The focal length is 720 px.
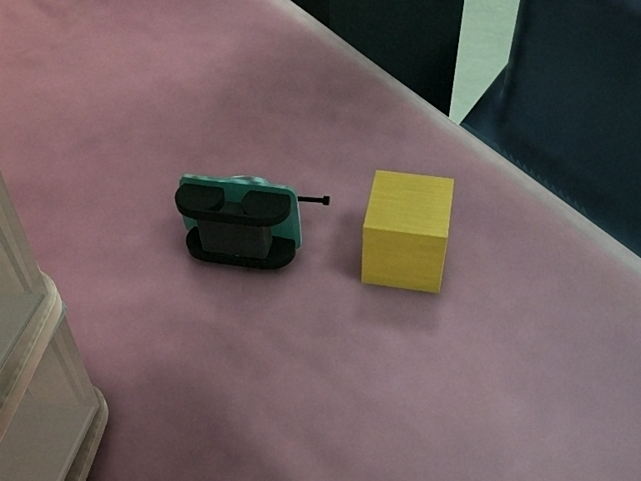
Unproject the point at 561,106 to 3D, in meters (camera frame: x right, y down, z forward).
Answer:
(0.187, -0.104, 0.561)

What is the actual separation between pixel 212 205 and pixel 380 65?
39.2cm

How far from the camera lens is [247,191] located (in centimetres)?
29.5

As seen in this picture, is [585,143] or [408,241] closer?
[408,241]

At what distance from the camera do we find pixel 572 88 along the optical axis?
1.784 feet

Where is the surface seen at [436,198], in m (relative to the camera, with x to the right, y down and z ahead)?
(0.047, -0.017, 0.289)

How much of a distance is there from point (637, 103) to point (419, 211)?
295 mm

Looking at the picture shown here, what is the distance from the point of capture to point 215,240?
30.0cm

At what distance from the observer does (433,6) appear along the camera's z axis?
631 mm

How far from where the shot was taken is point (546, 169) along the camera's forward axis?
599 millimetres

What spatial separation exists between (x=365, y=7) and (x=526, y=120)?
0.533 ft

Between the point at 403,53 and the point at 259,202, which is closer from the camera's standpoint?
the point at 259,202

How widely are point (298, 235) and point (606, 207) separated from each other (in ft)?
1.134

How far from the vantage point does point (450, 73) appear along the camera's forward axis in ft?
2.286

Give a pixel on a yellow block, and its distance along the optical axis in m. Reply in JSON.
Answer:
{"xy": [406, 218], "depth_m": 0.281}

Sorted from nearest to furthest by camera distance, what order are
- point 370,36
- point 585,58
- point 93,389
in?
1. point 93,389
2. point 585,58
3. point 370,36

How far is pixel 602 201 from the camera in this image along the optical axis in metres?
0.564

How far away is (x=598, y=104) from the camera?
530 mm
